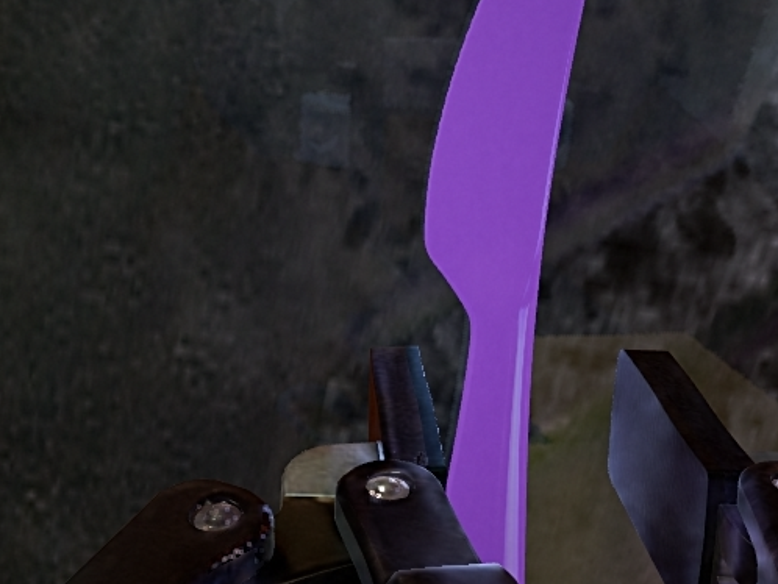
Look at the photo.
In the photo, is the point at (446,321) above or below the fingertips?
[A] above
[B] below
[A]
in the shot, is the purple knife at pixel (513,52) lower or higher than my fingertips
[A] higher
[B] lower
[A]
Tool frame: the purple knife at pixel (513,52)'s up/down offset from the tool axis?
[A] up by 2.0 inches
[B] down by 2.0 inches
[A]
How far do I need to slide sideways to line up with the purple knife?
Right by 0.2 inches.
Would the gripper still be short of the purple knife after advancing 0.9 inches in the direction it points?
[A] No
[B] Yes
[B]
